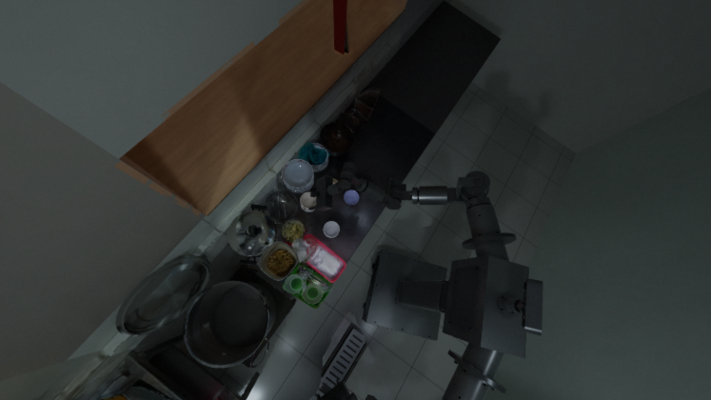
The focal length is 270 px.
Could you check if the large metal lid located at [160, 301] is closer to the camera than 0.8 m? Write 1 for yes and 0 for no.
0
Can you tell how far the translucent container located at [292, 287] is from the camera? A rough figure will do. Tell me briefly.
The depth is 1.5 m.
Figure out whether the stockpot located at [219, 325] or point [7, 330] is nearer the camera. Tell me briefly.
Point [7, 330] is closest.
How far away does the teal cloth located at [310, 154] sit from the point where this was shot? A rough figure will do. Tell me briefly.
Close to 1.6 m.
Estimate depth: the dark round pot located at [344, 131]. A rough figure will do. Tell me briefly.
Approximately 1.7 m.
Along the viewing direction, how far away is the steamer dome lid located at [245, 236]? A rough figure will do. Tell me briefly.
About 1.3 m.
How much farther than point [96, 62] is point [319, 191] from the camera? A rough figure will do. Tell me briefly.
Just about 0.9 m.
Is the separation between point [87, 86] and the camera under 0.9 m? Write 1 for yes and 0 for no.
1
